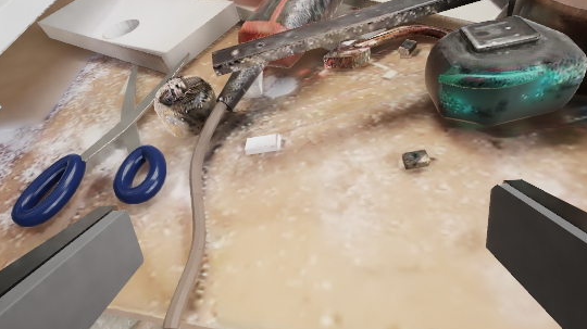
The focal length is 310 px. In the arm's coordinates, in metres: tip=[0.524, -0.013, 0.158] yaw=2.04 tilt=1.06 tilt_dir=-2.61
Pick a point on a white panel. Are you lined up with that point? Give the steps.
White panel: pixel (110, 30)
Spot straight below the gripper: (338, 313)
Offset right in the image ≈ -0.197 m
Offset up in the image ≈ 0.287 m
Image right, in the arm's axes = (cos(yaw), sin(yaw)) = (cos(2.04), sin(2.04)) = (-0.452, 0.892)
Image up, in the arm's axes = (-sin(yaw), cos(yaw)) = (-0.892, -0.452)
Move = offset right × image right + offset up × image up = -0.197 × (-0.452, 0.892) + 0.287 × (-0.892, -0.452) = (-0.167, -0.305) m
New position = tip + move = (0.524, -0.013) + (-0.167, -0.305) = (0.357, -0.318) m
Distance to move = √((-0.167)² + (-0.305)²) = 0.348 m
Lined up (within 0.02 m)? 0.348 ≥ 0.02, so no
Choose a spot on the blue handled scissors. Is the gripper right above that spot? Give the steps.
Blue handled scissors: pixel (70, 175)
Spot straight below the gripper: (338, 313)
Offset right in the image ≈ -0.156 m
Offset up in the image ≈ 0.096 m
Image right, in the arm's axes = (cos(yaw), sin(yaw)) = (cos(2.04), sin(2.04)) = (-0.452, 0.892)
Image up, in the arm's axes = (-sin(yaw), cos(yaw)) = (-0.892, -0.452)
Move = offset right × image right + offset up × image up = -0.156 × (-0.452, 0.892) + 0.096 × (-0.892, -0.452) = (-0.015, -0.183) m
New position = tip + move = (0.524, -0.013) + (-0.015, -0.183) = (0.509, -0.196) m
Distance to move = √((-0.015)² + (-0.183)²) = 0.184 m
Lined up (within 0.02 m)? 0.184 ≥ 0.02, so no
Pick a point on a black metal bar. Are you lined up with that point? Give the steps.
Black metal bar: pixel (423, 5)
Spot straight below the gripper: (338, 313)
Offset right in the image ≈ 0.063 m
Offset up in the image ≈ 0.140 m
Image right, in the arm's axes = (cos(yaw), sin(yaw)) = (cos(2.04), sin(2.04)) = (-0.452, 0.892)
Image up, in the arm's axes = (-sin(yaw), cos(yaw)) = (-0.892, -0.452)
Move = offset right × image right + offset up × image up = 0.063 × (-0.452, 0.892) + 0.140 × (-0.892, -0.452) = (-0.153, -0.007) m
New position = tip + move = (0.524, -0.013) + (-0.153, -0.007) = (0.371, -0.020) m
Distance to move = √((-0.153)² + (-0.007)²) = 0.153 m
Lined up (within 0.02 m)? 0.153 ≥ 0.02, so no
